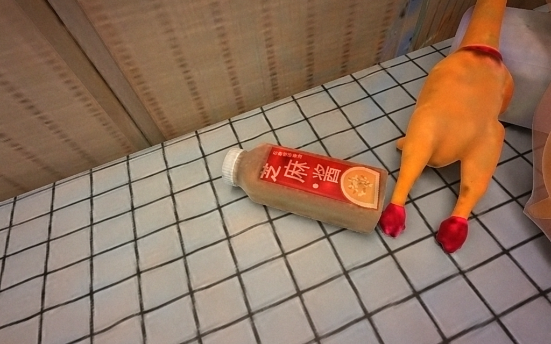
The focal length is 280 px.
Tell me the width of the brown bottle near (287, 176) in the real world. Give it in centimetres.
Approx. 6.4 centimetres.
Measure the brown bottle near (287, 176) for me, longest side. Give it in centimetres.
Approx. 14.5 centimetres.
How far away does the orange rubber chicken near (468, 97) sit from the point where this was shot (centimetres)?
Approx. 24.1 centimetres.
